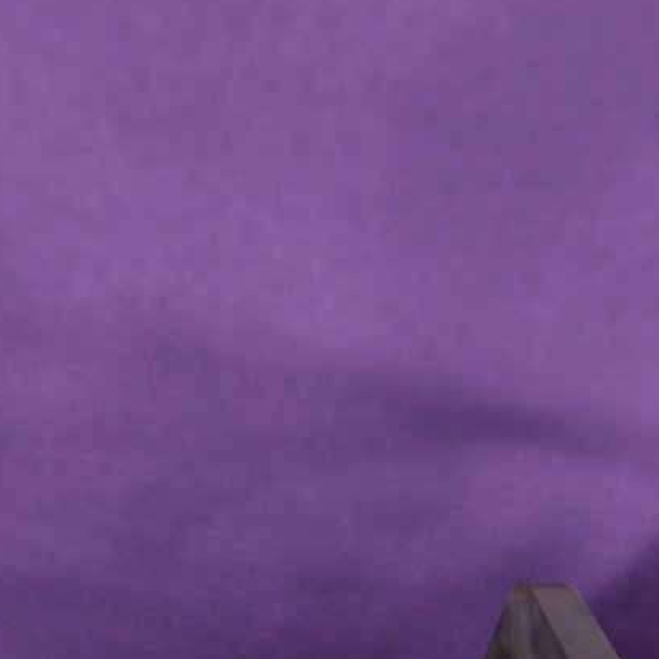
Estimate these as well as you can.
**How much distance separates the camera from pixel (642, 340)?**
roughly 10.3 cm

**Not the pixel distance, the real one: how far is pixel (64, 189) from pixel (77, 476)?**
roughly 4.0 cm

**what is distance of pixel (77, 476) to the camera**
roughly 9.5 cm

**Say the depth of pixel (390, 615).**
roughly 11.9 cm

